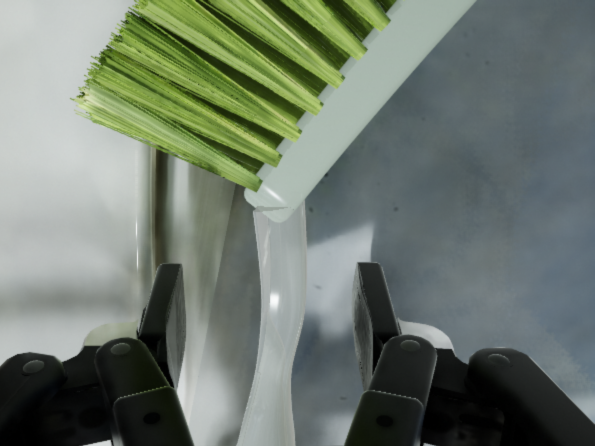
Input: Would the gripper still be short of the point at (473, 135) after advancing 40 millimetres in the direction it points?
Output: nope
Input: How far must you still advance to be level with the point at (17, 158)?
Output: 5.0 centimetres
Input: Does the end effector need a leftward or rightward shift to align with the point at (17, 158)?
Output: left
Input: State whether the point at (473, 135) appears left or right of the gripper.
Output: right
